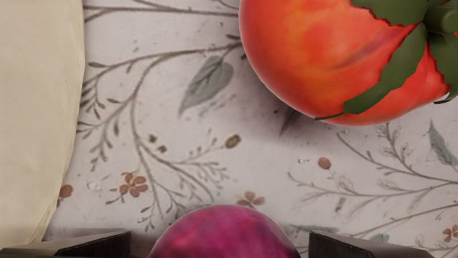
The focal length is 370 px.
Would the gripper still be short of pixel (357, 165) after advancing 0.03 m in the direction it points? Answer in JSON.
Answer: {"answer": false}
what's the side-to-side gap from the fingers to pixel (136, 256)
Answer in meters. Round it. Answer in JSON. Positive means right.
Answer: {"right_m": -0.04}
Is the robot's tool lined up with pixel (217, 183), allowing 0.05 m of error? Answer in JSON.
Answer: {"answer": true}
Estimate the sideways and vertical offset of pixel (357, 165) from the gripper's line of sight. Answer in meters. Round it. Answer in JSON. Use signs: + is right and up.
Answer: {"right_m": 0.07, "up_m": 0.03}
